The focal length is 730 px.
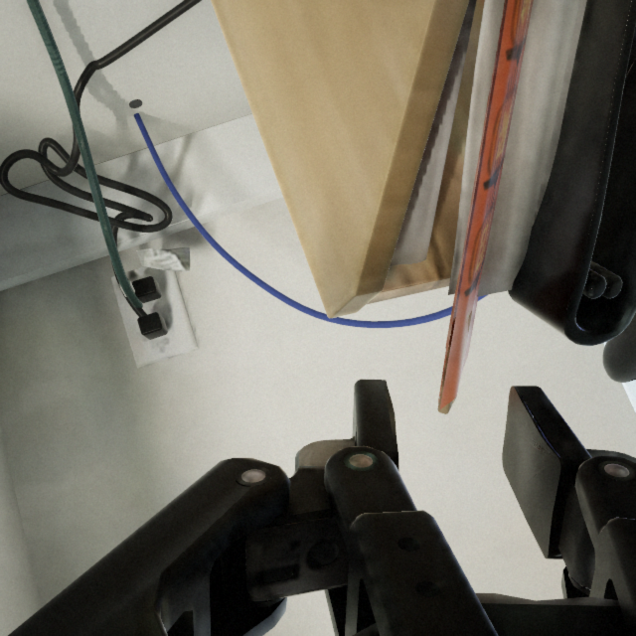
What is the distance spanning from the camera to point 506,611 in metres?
0.095

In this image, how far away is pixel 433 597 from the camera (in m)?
0.086

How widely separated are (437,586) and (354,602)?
20mm

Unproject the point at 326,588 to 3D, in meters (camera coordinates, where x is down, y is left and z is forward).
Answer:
(0.046, -0.001, 0.125)

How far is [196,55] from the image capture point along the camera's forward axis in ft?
2.335

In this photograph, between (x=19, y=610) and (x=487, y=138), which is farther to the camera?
(x=19, y=610)

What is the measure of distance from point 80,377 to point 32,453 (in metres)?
0.094

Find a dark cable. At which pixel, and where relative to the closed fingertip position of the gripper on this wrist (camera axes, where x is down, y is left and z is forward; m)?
[39,19], offset (-0.256, 0.246, 0.394)

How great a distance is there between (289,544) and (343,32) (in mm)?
105

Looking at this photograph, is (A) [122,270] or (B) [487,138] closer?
(B) [487,138]

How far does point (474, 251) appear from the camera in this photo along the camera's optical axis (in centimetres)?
17.0

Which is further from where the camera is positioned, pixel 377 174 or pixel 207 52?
pixel 207 52

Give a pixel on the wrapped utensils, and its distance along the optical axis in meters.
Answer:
[542,112], 0.172 meters

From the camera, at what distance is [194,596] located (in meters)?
0.102

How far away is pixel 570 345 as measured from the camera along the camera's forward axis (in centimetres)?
78.3

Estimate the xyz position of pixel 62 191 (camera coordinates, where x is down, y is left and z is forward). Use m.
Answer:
(-0.143, 0.289, 0.826)

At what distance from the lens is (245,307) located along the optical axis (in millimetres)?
807

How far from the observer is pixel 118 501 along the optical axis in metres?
0.759

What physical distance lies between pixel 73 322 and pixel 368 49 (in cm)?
72.0
